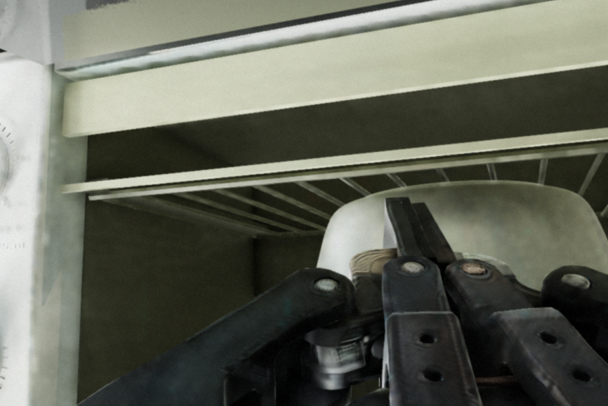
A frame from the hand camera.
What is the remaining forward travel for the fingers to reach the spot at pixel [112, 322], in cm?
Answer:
Around 7.9 centimetres.
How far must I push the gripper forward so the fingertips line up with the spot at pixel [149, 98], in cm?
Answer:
Around 8.3 centimetres.
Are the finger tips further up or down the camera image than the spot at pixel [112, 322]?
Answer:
Up.
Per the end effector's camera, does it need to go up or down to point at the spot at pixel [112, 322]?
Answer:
Down.
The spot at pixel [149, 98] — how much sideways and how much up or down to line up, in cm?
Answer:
Left 8.7 centimetres and up 1.9 centimetres.
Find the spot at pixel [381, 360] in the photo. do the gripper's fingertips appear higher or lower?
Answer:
Higher.
